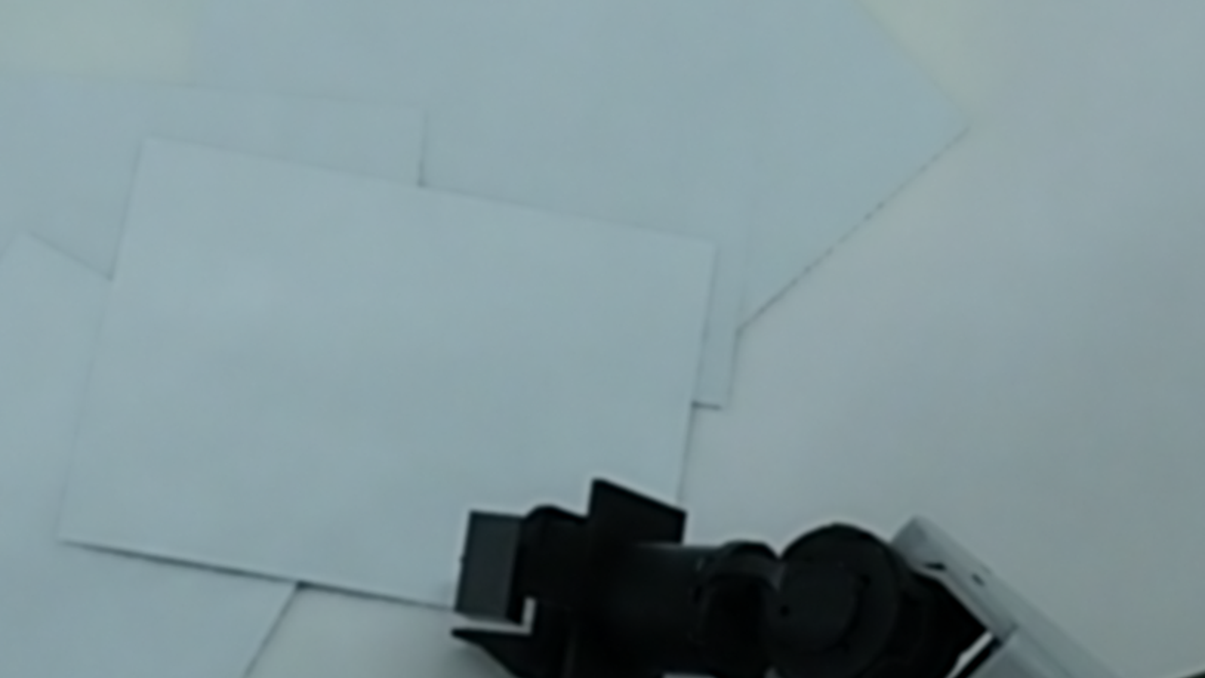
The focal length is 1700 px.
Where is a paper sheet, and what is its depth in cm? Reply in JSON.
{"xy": [527, 378], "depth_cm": 86.4}
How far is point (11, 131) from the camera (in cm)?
86.5
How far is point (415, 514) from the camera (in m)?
0.845
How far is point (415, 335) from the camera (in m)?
0.860
